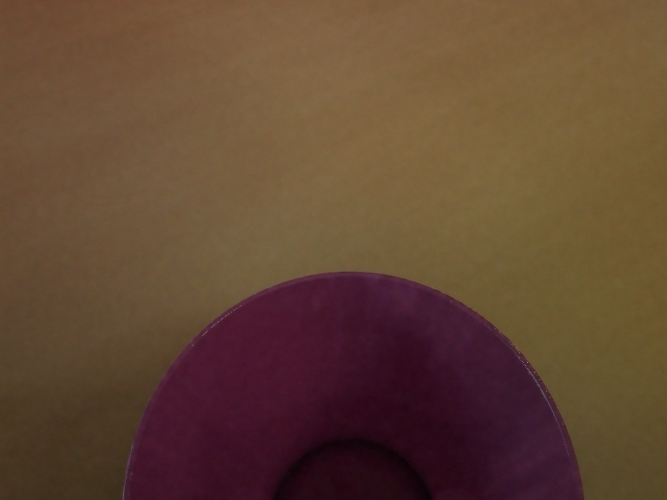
Operator: When you look at this picture and think about how far things are from the camera, which would you say is nearer, the spot at (363, 445) or the spot at (369, 351)?
Robot: the spot at (369, 351)
Operator: between the spot at (49, 105) and the spot at (131, 202) which is further from camera
Robot: the spot at (49, 105)
Operator: Which is at less depth: the spot at (150, 82) or the spot at (87, 346)?
Robot: the spot at (87, 346)
